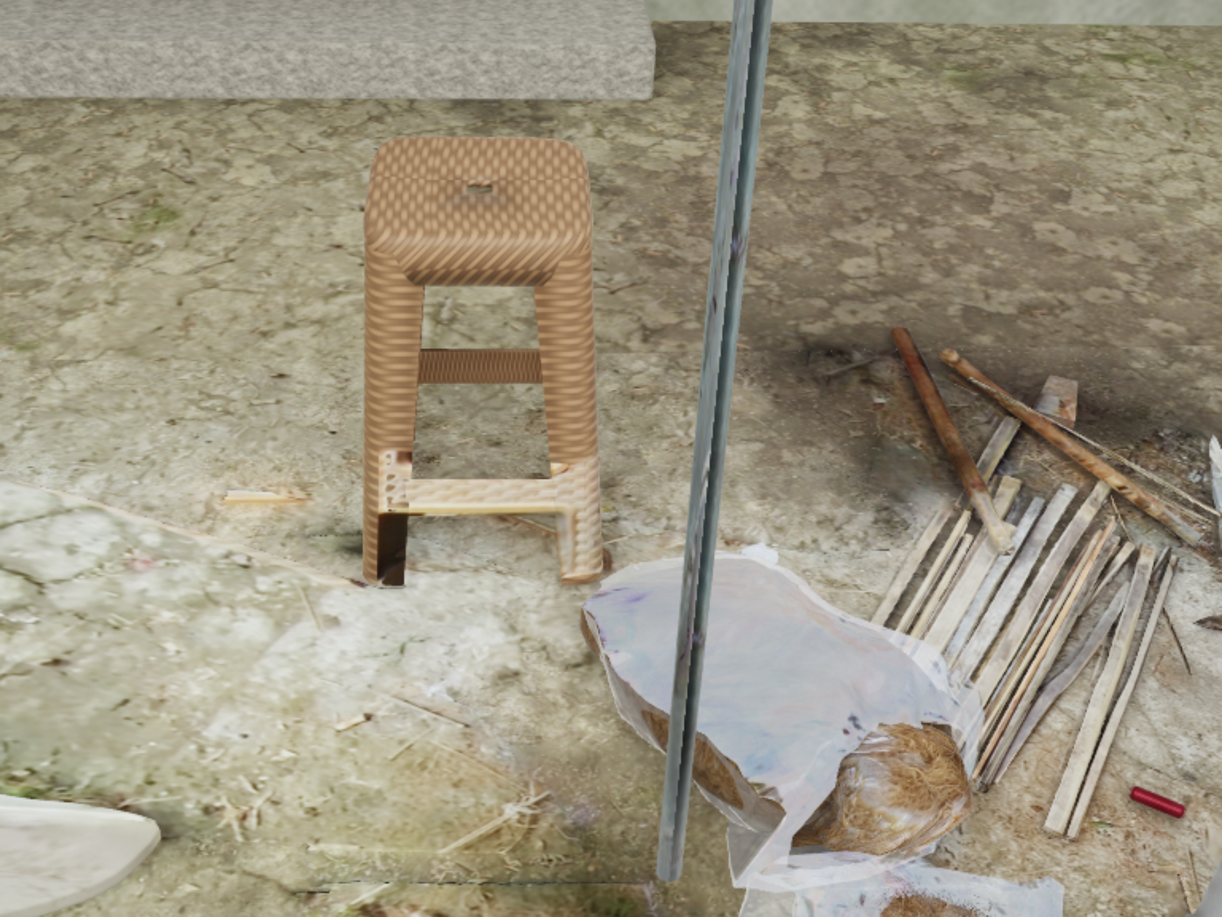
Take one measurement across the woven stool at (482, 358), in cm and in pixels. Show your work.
Real span ~ 42.1 cm
Endpoints: (482, 136), (482, 515)
Span in pixels = 515 - 136 = 379 px
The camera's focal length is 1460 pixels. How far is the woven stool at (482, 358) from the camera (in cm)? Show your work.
Depth = focal length * real span / span in pixels = 1460 * 42.1 / 379 = 162.2 cm
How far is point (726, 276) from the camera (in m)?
1.02
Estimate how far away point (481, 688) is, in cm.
159.3
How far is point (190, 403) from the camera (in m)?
1.98
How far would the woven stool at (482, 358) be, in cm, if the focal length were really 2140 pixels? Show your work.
Depth = focal length * real span / span in pixels = 2140 * 42.1 / 379 = 237.7 cm
